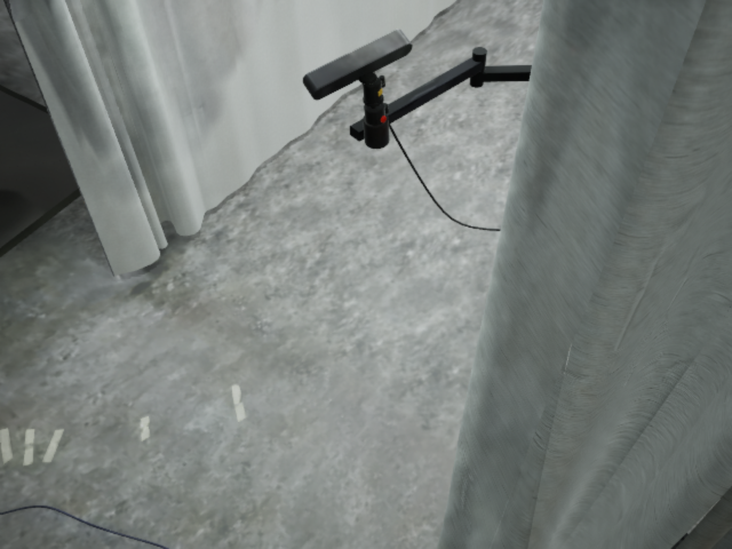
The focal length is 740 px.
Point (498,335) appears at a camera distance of 0.8 m.
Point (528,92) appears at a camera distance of 0.6 m.
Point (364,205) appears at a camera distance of 2.7 m.
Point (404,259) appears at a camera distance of 2.5 m.
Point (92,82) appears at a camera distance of 2.0 m.
